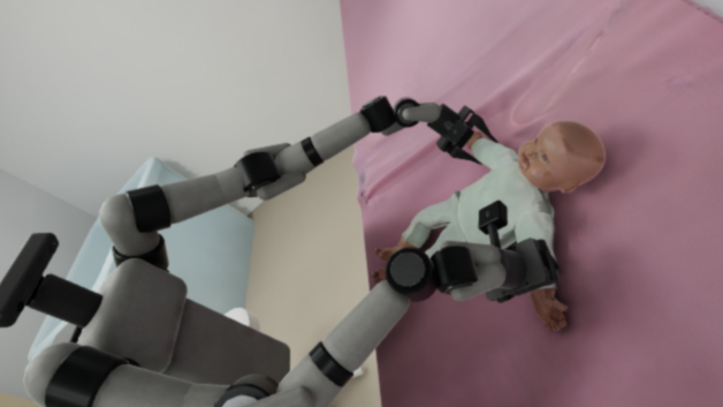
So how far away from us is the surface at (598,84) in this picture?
From the viewpoint of this photo, the surface at (598,84) is 91.9 cm away.

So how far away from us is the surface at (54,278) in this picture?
From the viewpoint of this photo, the surface at (54,278) is 77.1 cm away.

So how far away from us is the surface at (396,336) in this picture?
From the viewpoint of this photo, the surface at (396,336) is 95.0 cm away.

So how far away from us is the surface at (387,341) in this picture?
From the viewpoint of this photo, the surface at (387,341) is 96.0 cm away.

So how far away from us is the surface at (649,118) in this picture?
From the viewpoint of this photo, the surface at (649,118) is 79.7 cm away.

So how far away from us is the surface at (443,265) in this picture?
From the viewpoint of this photo, the surface at (443,265) is 63.8 cm away.

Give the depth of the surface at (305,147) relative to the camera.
The distance between the lens and the surface at (305,147) is 98.6 cm.

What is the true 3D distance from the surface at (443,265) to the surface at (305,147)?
The segment joining the surface at (443,265) and the surface at (305,147) has a length of 46.2 cm.

